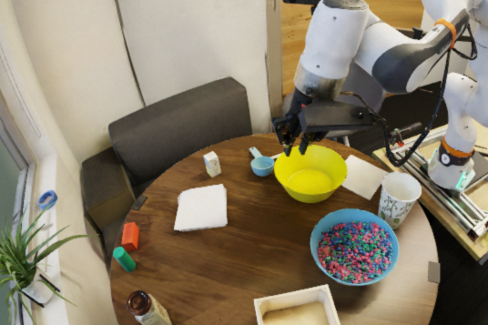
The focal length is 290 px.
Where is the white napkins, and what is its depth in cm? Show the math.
Location: (193, 212)
Edge pixels: (177, 211), (226, 204)
Size in the image = sqrt((226 - 177)**2 + (211 - 204)**2) = 49 px
Physical size ~ 12.2 cm
Distance = focal length * physical size / size in the image = 290 * 12.2 / 49 = 72.2 cm
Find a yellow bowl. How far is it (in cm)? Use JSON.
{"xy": [304, 175], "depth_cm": 76.0}
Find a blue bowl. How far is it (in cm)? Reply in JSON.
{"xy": [344, 213], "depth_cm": 60.5}
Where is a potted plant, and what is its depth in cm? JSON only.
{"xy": [28, 281], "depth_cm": 60.8}
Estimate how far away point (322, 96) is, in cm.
47.3
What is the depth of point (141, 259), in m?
0.603
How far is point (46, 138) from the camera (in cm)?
116.0
